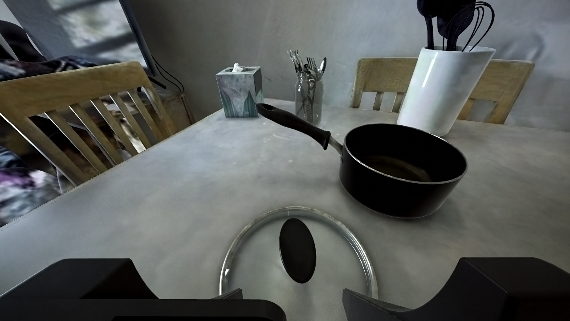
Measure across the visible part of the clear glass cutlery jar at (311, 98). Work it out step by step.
Physical size ≈ 7.6 cm
Opposite edges: (294, 98), (323, 98)
Size in the image = 323 - 294 = 29 px
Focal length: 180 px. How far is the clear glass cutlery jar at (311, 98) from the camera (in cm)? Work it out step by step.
Depth = focal length * physical size / size in the image = 180 * 7.6 / 29 = 47.2 cm
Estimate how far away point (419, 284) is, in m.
0.20
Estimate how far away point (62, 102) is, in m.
0.58
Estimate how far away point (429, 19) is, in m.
0.41
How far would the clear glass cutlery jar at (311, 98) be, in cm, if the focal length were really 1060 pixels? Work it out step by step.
Depth = focal length * physical size / size in the image = 1060 * 7.6 / 29 = 277.8 cm
